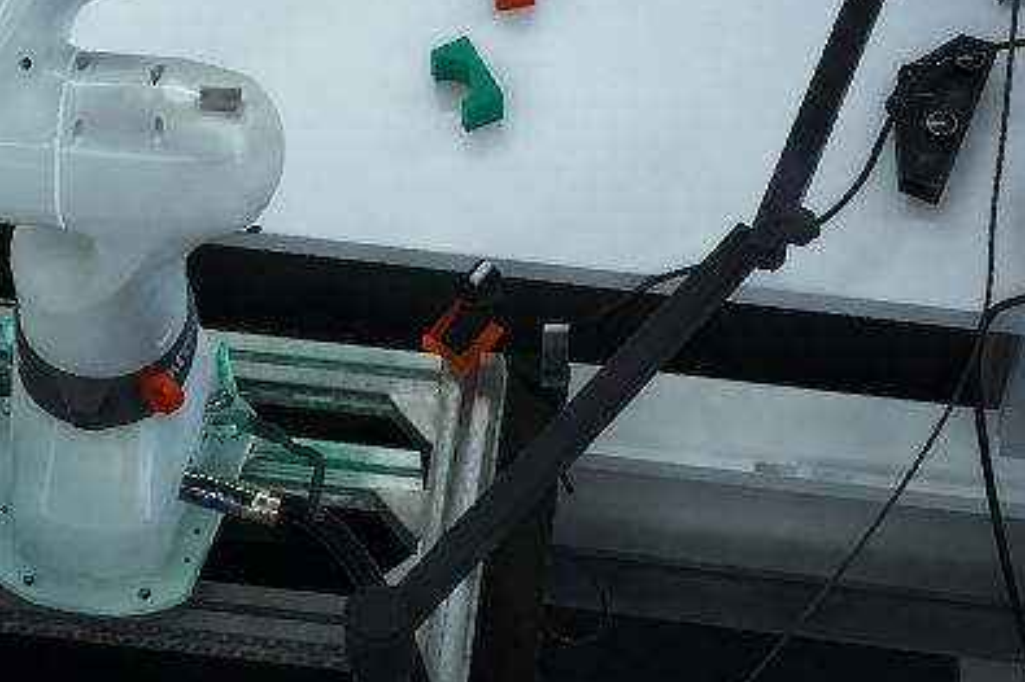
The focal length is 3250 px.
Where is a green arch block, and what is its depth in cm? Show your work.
Location: (486, 92)
Endpoints: (443, 45), (490, 122)
Apparent size = √((490 - 443)² + (122 - 45)²) = 90 px
Real size ≈ 6.7 cm
Depth = focal length × real size / apparent size = 3250 × 6.7 / 90 = 241.9 cm
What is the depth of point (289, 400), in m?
2.29
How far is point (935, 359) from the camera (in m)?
3.12
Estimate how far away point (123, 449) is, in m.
2.13
